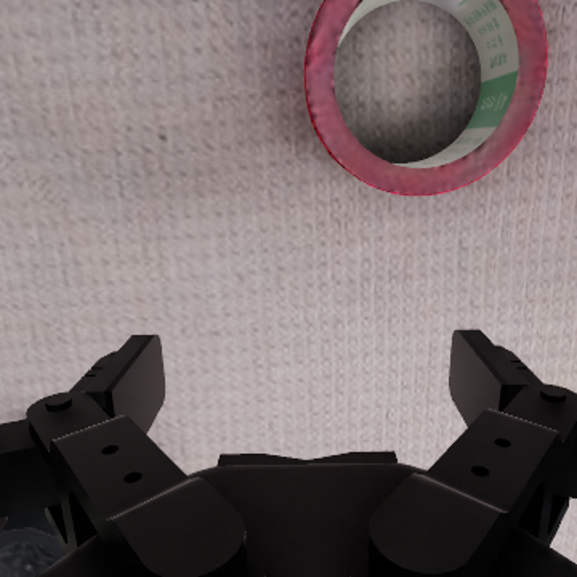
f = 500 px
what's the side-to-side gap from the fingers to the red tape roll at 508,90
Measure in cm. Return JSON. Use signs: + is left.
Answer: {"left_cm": -8.6}
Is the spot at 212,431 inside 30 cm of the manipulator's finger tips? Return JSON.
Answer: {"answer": true}
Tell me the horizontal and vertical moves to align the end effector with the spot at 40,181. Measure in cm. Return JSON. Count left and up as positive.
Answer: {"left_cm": 13.8, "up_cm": 4.2}
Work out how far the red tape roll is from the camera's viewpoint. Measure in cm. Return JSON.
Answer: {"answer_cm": 21.1}
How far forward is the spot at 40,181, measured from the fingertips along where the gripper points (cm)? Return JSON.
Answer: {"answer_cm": 12.5}
